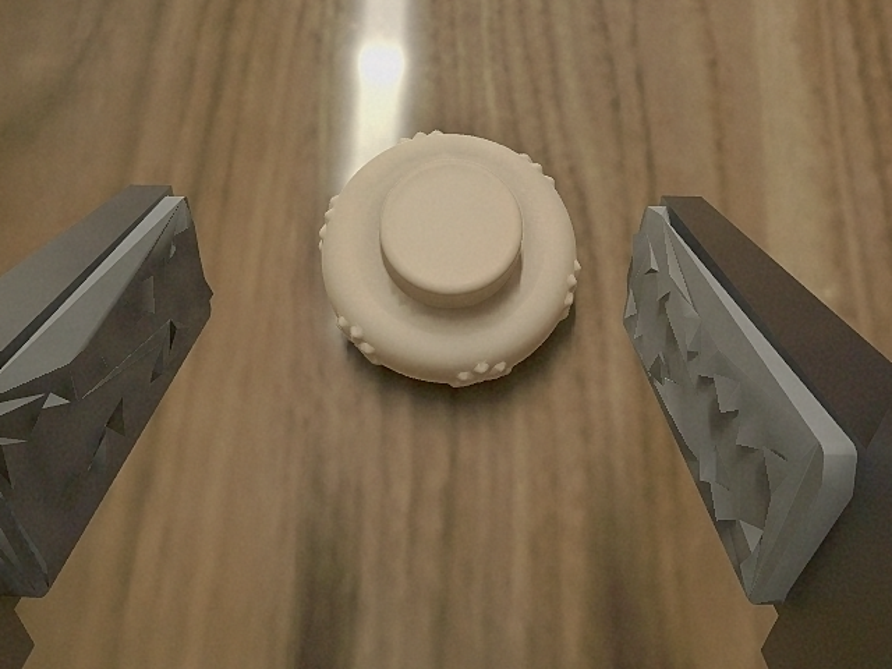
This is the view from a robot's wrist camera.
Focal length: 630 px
Operator: Sideways move to line up with the small pale ring at (407, 289), please. Measure in millimeters. Tell me briefly.
Robot: Roughly 4 millimetres left for the small pale ring at (407, 289).
Operator: Are the gripper and the surface at (315, 101) aligned to within 10 millimetres?
Robot: No.
Operator: Suppose you drive the end effector forward by 60 millimetres. Would you still come up short of the surface at (257, 481)?
Robot: No.
Operator: Is the surface at (834, 46) less than 77 millimetres from the gripper's fingertips?
Robot: No.
